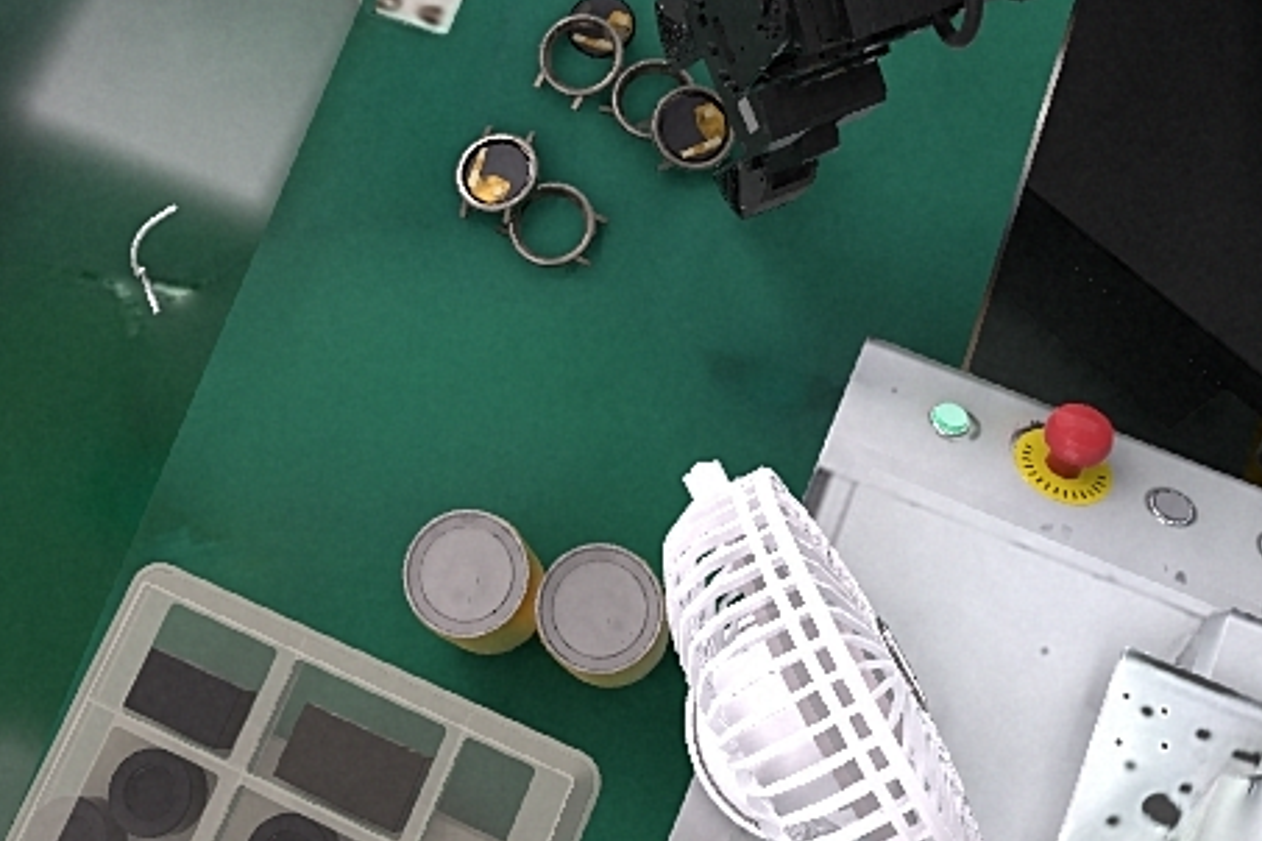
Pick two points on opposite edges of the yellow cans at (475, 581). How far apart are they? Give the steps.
Real size ≈ 5.5 cm
Edge pixels: (429, 628), (520, 537)
Size in the image = √((520 - 429)² + (628 - 537)²) = 129 px
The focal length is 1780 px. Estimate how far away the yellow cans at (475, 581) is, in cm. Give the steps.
Distance = focal length × real size / size in the image = 1780 × 5.5 / 129 = 75.9 cm
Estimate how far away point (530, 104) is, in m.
0.931
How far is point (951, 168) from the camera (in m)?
0.902
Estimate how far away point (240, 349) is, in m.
0.904
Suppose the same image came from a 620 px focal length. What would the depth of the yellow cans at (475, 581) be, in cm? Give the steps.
Distance = focal length × real size / size in the image = 620 × 5.5 / 129 = 26.4 cm
